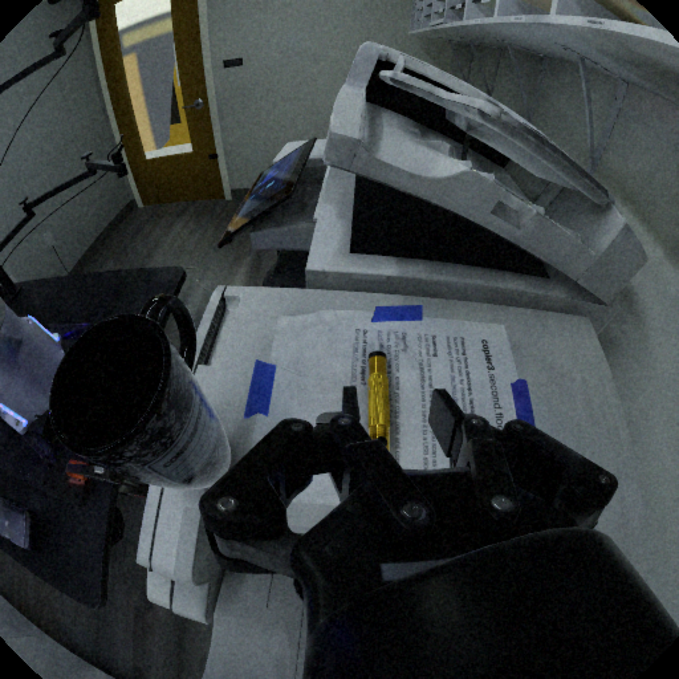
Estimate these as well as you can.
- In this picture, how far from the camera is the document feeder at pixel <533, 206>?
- ~303 millimeters.
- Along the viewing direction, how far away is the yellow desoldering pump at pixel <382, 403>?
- ~276 millimeters.
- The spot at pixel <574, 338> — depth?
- ~350 millimeters.
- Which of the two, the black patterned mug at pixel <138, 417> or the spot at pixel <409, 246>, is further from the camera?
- The spot at pixel <409, 246>.
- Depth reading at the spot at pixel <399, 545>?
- ~64 millimeters.
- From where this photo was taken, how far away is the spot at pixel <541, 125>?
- ~659 millimeters.
